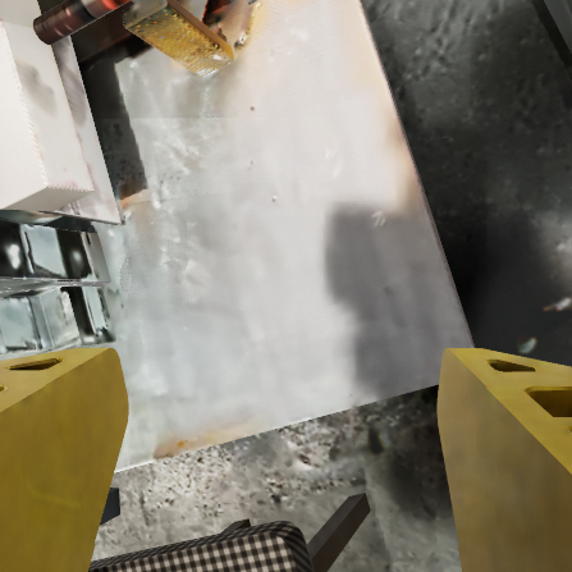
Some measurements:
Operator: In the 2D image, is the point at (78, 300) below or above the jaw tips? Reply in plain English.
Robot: The point at (78, 300) appears above the jaw tips in the 2D image.
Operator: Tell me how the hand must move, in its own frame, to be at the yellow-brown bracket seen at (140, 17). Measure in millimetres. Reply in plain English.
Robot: For the jaws to reach the yellow-brown bracket, they need to travel 93 mm left, 24 mm up and 281 mm forward.
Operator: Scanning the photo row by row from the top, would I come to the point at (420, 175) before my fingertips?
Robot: Yes.
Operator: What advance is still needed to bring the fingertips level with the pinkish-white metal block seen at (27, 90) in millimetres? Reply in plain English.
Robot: Along the gripper's pointing direction, the pinkish-white metal block seen at (27, 90) lies ahead of the fingertips by 256 mm.
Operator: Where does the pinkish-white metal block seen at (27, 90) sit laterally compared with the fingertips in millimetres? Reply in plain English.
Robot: The lateral offset of the pinkish-white metal block seen at (27, 90) from the gripper fingertips is 152 mm left.
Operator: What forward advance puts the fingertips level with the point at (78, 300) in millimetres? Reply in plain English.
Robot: Looking down the gripper's axis, the fingertips are behind the point at (78, 300) by 268 mm.
